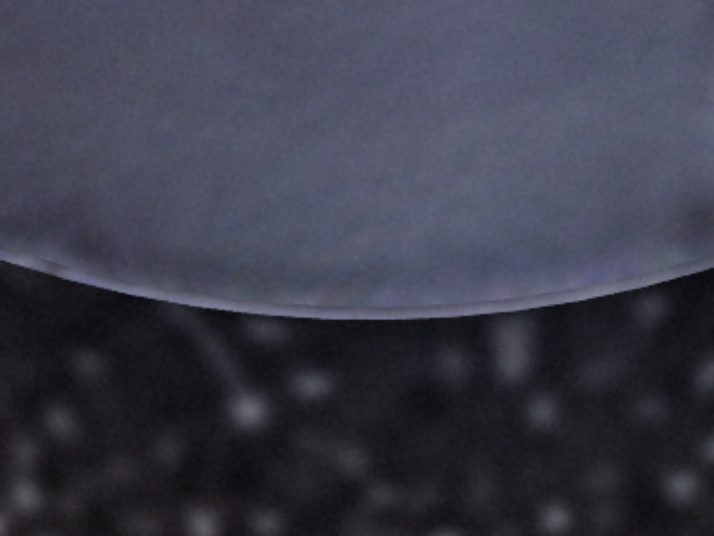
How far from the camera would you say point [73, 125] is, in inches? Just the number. 3.5
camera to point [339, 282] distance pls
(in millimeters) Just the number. 88
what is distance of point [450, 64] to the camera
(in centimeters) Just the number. 8.9
